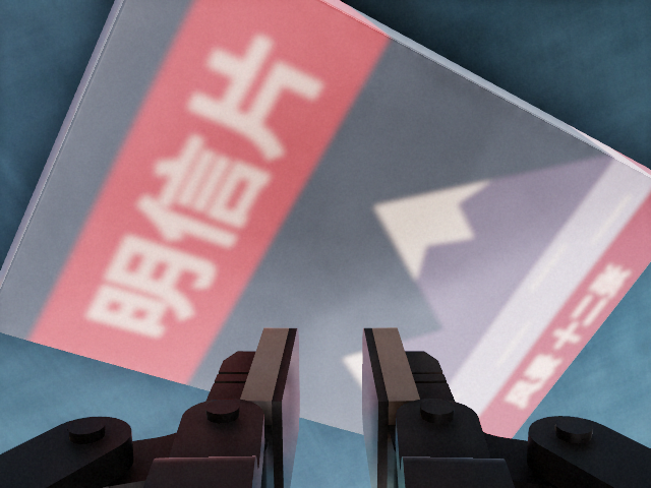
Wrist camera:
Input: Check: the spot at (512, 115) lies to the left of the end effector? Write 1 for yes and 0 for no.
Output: 0
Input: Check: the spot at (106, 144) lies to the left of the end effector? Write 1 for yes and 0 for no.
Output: 1
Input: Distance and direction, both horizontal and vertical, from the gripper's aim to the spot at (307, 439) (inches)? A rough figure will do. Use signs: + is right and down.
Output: (0, 2)
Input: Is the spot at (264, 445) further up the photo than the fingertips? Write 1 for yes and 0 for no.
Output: 0
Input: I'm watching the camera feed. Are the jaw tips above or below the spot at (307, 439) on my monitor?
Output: above
